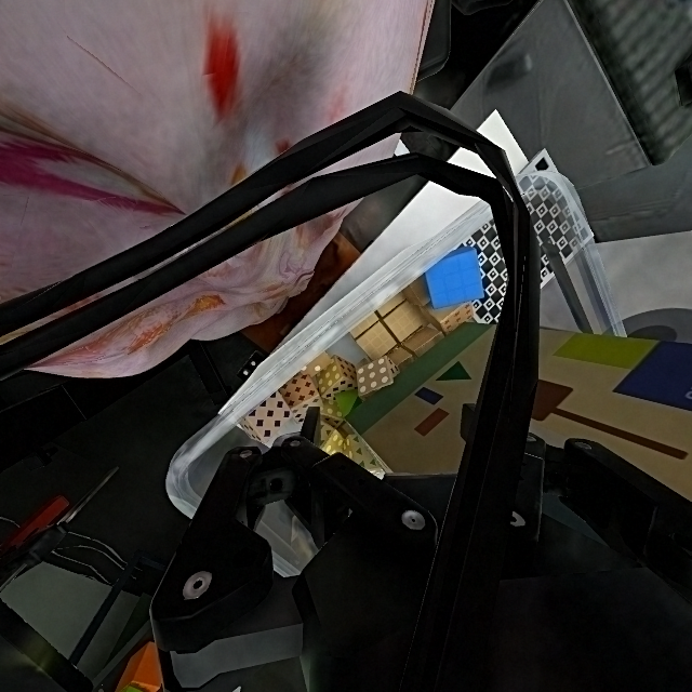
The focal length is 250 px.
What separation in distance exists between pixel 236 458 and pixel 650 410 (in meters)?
0.252

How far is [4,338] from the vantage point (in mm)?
112

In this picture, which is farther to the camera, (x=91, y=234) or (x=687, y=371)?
(x=687, y=371)

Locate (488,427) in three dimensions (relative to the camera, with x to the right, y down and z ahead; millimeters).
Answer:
(16, 9, 28)

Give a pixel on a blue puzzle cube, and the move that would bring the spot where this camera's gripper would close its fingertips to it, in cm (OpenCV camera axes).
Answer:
(453, 276), offset (9.8, -12.4, 12.8)

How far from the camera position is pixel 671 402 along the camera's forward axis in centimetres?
16.5

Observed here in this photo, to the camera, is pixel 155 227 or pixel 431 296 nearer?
pixel 155 227

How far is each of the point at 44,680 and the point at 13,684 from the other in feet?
0.094

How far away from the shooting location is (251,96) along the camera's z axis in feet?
0.234

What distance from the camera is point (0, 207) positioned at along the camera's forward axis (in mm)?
71

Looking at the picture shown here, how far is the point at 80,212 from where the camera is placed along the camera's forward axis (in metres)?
0.084

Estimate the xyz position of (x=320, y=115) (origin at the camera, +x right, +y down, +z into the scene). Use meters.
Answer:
(-0.009, -0.086, 0.095)

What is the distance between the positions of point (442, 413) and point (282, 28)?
0.867ft

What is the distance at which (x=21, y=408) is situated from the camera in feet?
1.309

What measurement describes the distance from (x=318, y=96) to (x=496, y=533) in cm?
12.6

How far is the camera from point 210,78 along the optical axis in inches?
2.40

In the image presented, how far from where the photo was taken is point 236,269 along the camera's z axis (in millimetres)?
138

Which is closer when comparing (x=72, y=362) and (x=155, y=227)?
(x=155, y=227)
